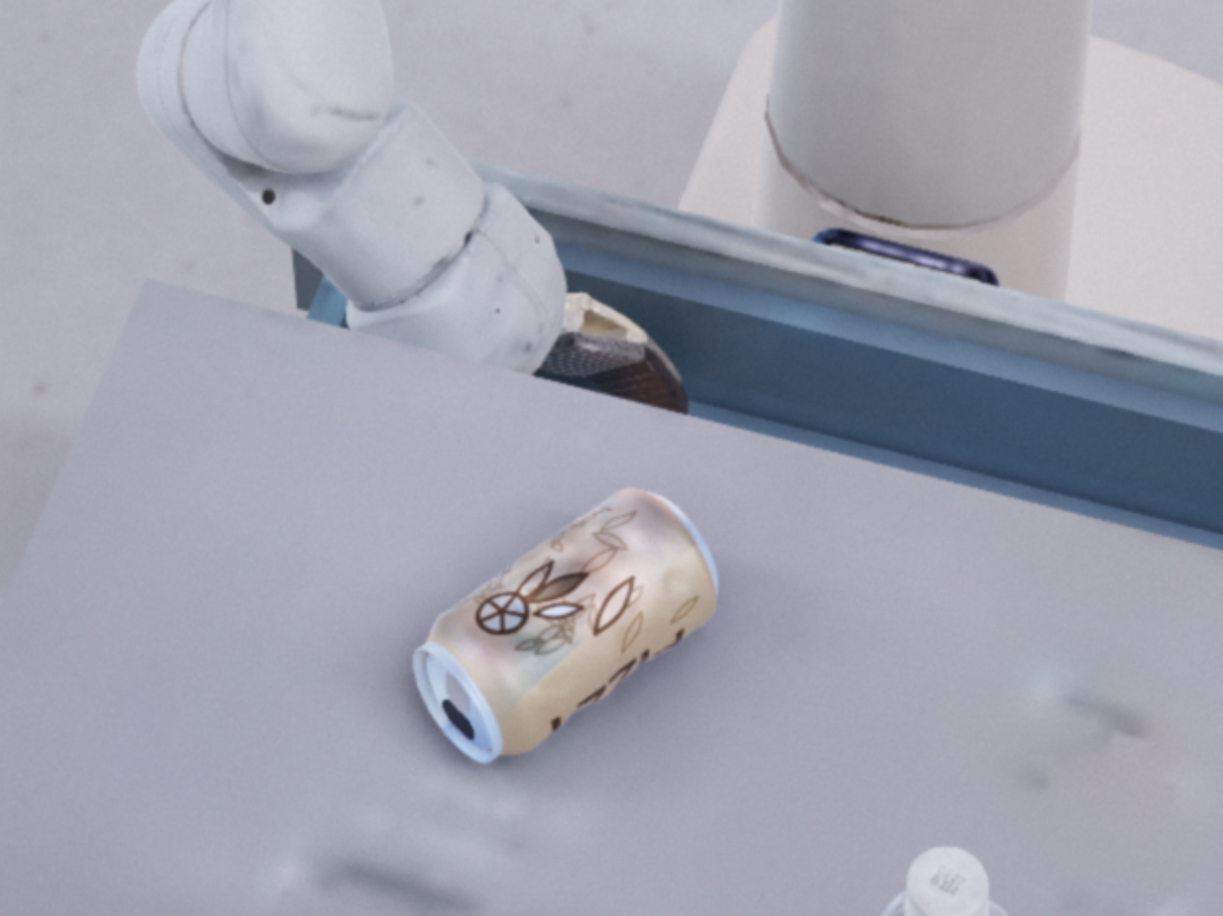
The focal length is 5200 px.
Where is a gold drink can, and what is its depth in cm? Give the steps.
Position in the image: (634, 555)
Endpoints: (434, 719), (697, 529)
Size in pixels = √((697 − 434)² + (719 − 529)²) = 324 px
Actual size ≈ 12.9 cm
Depth = focal length × actual size / size in pixels = 5200 × 12.9 / 324 = 207.0 cm
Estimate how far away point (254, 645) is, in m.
2.091
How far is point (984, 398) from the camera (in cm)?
236.7
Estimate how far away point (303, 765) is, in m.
2.058
